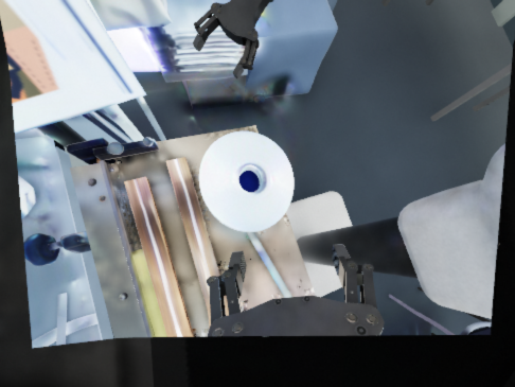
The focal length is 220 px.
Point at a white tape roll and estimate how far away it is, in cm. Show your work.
Location: (247, 157)
Edges: (246, 131), (246, 232)
Size in pixels = 232 - 131 = 101 px
Real size ~ 15.6 cm
Distance from the camera = focal length * real size / size in pixels = 220 * 15.6 / 101 = 34.0 cm
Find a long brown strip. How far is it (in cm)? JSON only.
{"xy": [176, 322], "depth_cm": 33.1}
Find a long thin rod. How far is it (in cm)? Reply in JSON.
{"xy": [265, 254], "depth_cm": 38.3}
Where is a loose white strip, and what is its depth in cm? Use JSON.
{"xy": [60, 331], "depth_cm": 47.1}
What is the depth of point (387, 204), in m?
1.521
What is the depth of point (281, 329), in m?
0.110
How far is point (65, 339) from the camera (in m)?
0.470
